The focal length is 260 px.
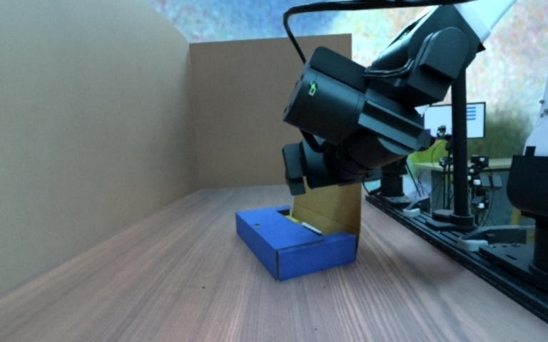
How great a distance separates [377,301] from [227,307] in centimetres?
19.9

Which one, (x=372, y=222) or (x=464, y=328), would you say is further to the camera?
(x=372, y=222)

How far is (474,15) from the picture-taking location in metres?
0.228

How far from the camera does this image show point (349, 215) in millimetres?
487

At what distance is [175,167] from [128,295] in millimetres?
763

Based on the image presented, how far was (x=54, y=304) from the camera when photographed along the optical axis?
1.254ft

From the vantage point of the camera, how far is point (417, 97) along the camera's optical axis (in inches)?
9.29

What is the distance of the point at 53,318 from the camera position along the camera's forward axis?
13.73 inches

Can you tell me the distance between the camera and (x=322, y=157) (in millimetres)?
331

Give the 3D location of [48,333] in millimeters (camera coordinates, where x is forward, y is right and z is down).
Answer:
(320, -275, 199)

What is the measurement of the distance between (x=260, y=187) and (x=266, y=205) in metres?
0.419

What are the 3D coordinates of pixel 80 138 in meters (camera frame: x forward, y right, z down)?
(0.607, -0.447, -0.075)

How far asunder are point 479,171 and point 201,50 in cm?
161.2

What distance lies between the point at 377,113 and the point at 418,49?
62 millimetres

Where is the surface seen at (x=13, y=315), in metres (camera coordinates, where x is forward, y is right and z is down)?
(0.360, -0.358, 0.199)

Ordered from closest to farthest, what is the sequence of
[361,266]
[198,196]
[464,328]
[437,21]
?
[437,21] < [464,328] < [361,266] < [198,196]

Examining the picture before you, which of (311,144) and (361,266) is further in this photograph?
(361,266)

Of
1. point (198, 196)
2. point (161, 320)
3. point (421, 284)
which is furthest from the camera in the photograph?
point (198, 196)

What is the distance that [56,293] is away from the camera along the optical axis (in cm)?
41.4

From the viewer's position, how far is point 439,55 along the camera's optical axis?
0.694 feet

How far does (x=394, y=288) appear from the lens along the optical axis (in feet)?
1.229

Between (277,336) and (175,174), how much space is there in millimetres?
928

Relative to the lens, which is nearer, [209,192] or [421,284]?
[421,284]
